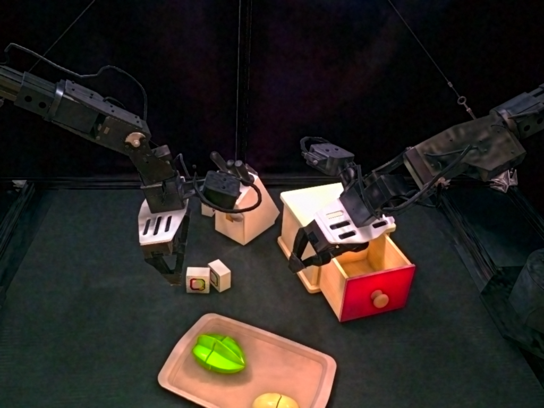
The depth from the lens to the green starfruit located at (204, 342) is 73.8 centimetres.
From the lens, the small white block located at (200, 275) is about 85.5 centimetres away.
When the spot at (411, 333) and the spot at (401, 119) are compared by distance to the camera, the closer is the spot at (411, 333).
